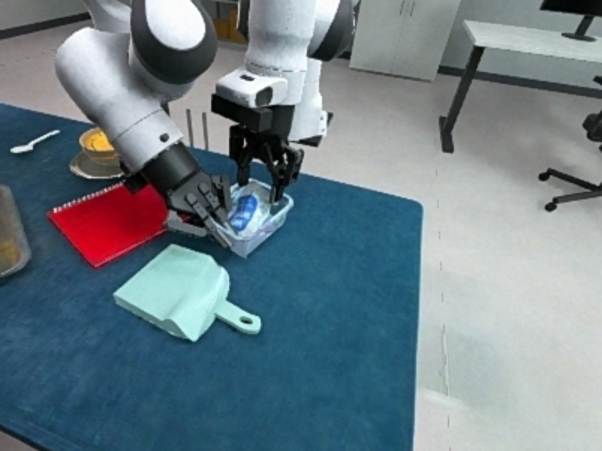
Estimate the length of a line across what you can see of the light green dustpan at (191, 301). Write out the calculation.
Actual size ≈ 12.0 cm
Endpoints: (173, 334), (214, 260)
Size in pixels = √((214 − 173)² + (334 − 260)²) = 85 px
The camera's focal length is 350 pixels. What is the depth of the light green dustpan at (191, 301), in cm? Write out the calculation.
Depth = focal length × actual size ÷ size in pixels = 350 × 12.0 ÷ 85 = 49.4 cm
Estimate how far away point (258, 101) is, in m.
0.448
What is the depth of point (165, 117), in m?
0.483
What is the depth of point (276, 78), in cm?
46.0
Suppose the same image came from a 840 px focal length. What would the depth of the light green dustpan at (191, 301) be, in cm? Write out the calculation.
Depth = focal length × actual size ÷ size in pixels = 840 × 12.0 ÷ 85 = 118.6 cm
